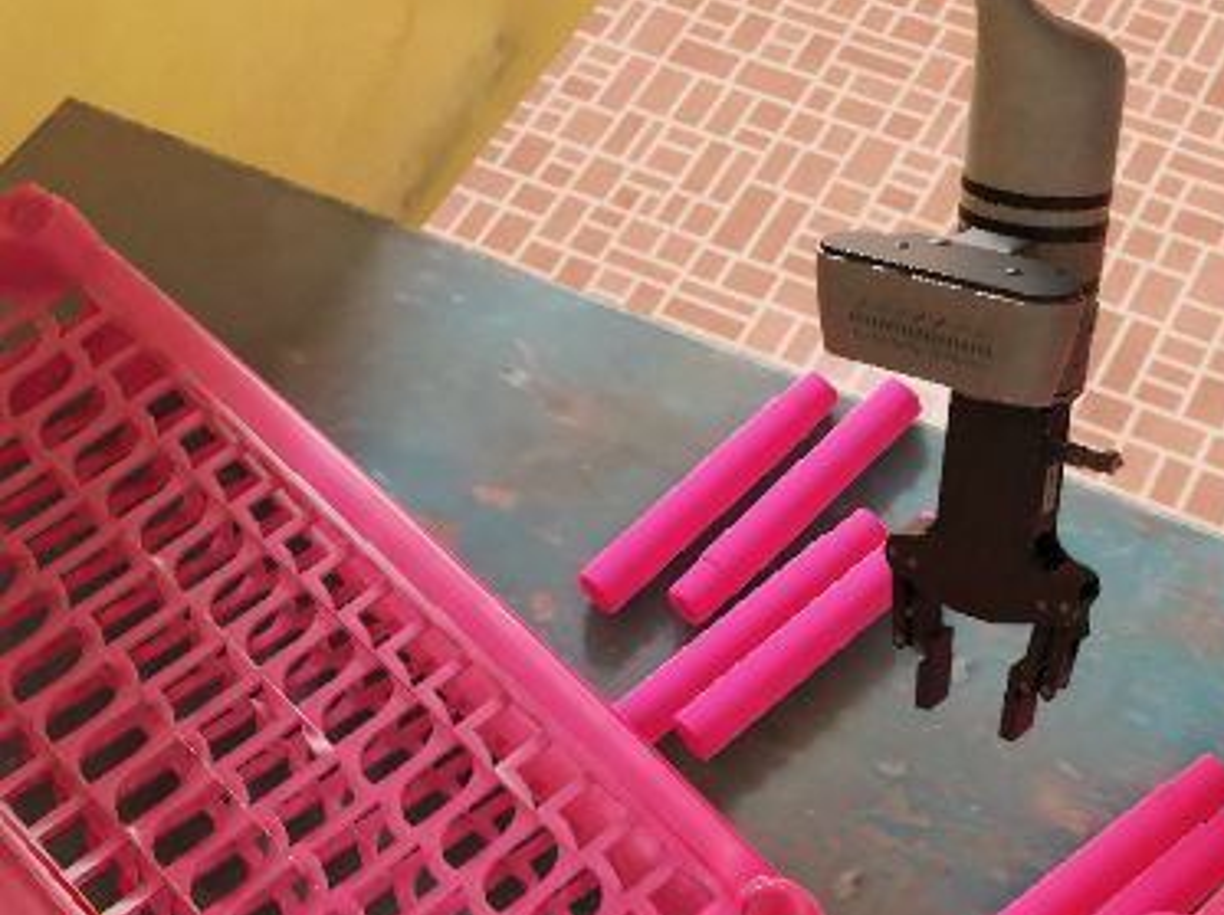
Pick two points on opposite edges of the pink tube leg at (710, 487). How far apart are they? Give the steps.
Real size ~ 16.8 cm
Opposite edges: (590, 598), (828, 380)
Apparent size = sqrt((828 - 590)**2 + (598 - 380)**2) = 323 px
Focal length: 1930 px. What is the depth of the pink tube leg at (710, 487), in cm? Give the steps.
Distance = focal length * real size / apparent size = 1930 * 16.8 / 323 = 100.4 cm
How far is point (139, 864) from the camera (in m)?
0.835
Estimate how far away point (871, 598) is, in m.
0.939
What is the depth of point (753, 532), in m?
0.959
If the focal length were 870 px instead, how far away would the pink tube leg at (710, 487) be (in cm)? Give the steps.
Distance = focal length * real size / apparent size = 870 * 16.8 / 323 = 45.3 cm
